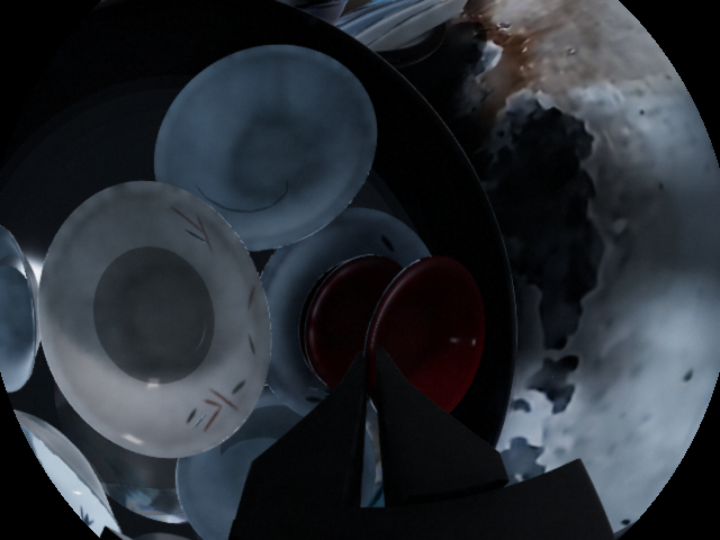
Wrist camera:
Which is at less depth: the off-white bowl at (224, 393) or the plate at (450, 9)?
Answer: The off-white bowl is closest.
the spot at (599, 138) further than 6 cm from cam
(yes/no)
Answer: yes
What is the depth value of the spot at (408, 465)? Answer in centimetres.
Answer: The spot at (408, 465) sits about 3.6 cm away.
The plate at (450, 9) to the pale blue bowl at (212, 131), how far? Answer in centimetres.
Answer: Somewhere around 25.3 cm.
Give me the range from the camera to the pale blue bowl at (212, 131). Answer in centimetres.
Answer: About 14.7 cm.
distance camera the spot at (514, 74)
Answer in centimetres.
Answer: Looks like 19.8 cm.
